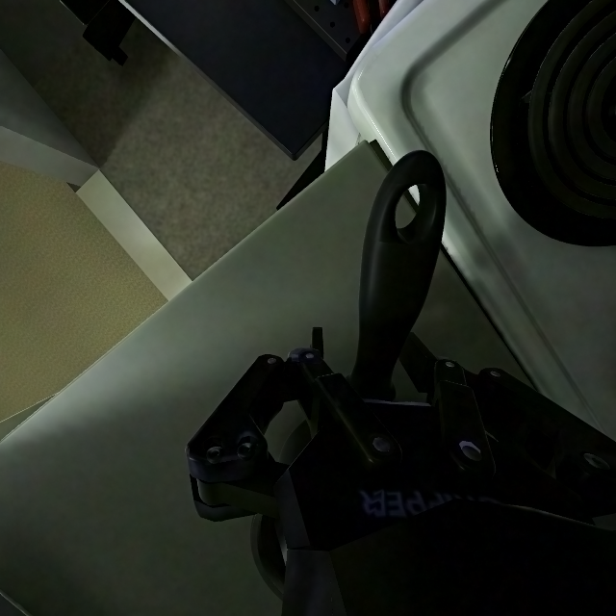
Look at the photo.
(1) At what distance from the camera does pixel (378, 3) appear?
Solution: ~27.3 centimetres
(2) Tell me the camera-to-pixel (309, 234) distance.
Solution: ~19.3 centimetres
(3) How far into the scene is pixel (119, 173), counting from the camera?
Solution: ~105.3 centimetres
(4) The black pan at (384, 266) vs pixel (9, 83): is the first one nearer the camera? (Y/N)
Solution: Y
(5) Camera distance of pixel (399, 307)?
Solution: ~10.9 centimetres
